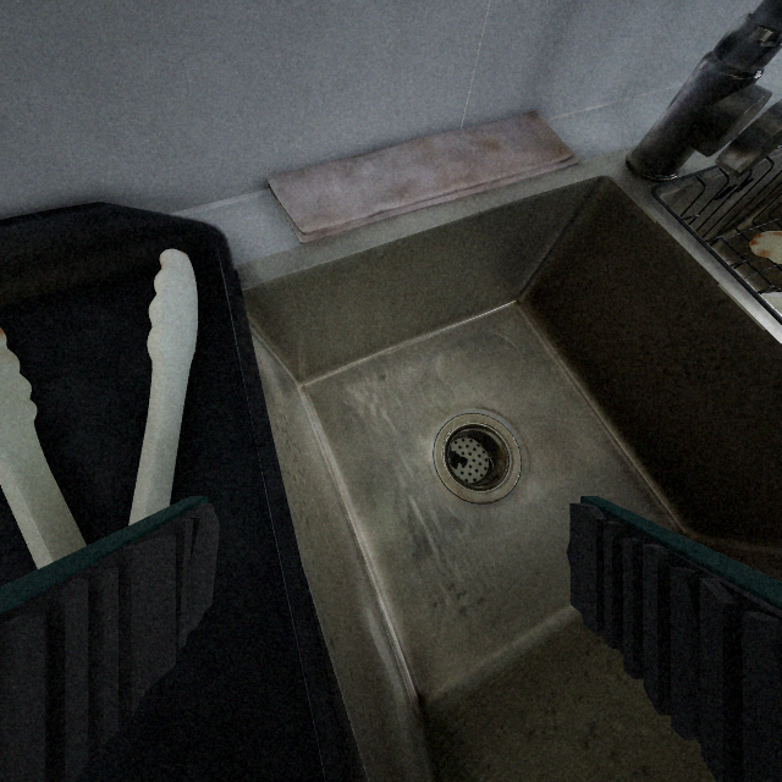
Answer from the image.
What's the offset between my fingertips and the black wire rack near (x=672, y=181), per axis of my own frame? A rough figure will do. 26 cm to the right, 23 cm up and 20 cm forward.
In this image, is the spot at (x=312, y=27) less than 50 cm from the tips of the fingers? Yes.
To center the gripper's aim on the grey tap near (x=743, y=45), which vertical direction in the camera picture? Up.
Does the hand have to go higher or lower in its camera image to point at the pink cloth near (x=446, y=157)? Up.
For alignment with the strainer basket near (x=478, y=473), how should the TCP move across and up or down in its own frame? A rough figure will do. 12 cm to the right and 8 cm down.
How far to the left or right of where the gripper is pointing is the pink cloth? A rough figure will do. 5 cm to the right.
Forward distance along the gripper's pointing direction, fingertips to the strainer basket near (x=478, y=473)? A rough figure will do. 32 cm.
